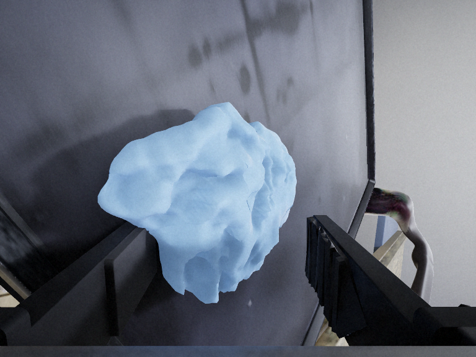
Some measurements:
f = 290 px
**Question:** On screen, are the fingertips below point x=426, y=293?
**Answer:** no

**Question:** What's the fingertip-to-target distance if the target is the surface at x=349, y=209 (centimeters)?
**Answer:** ~39.8 cm

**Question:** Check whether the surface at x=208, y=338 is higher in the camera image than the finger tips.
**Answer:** no

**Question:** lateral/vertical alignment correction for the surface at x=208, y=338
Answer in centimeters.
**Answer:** left: 1.7 cm; down: 9.2 cm

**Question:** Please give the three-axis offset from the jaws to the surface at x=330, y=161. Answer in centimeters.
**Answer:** right: 12.5 cm; up: 1.3 cm; forward: 24.8 cm

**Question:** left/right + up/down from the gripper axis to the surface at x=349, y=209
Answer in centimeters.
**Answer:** right: 19.1 cm; down: 7.8 cm

